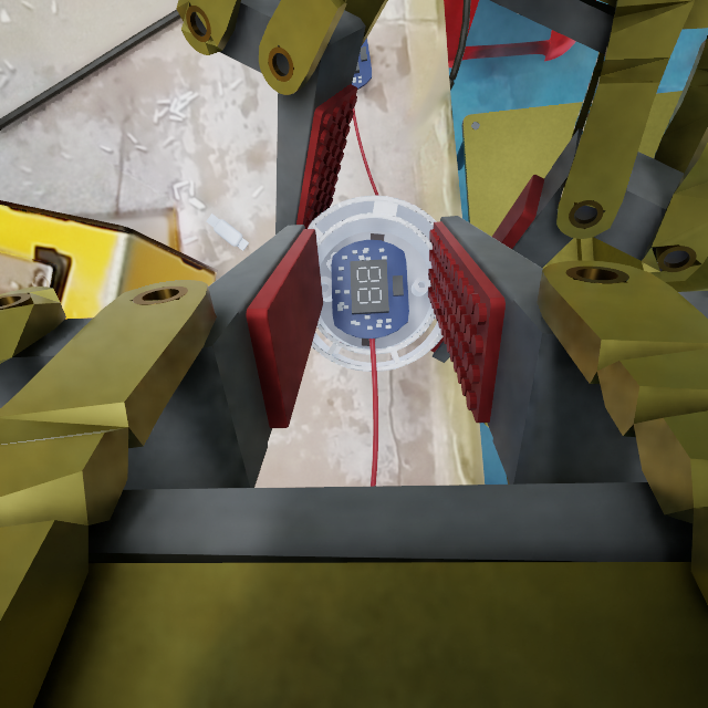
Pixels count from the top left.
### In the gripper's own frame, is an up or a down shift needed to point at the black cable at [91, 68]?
Up

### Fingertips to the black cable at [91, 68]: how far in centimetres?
20.5 centimetres

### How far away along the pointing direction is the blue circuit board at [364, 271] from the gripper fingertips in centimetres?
1.0 centimetres

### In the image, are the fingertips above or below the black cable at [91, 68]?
Below

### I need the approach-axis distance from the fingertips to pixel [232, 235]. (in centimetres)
9.2 centimetres

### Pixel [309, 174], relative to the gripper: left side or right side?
Left

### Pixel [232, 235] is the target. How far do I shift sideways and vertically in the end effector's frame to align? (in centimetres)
Left 6.9 centimetres, then down 1.2 centimetres

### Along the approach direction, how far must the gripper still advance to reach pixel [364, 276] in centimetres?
0.9 centimetres

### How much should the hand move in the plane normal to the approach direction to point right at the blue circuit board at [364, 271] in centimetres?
Left 0.3 centimetres, then down 0.4 centimetres

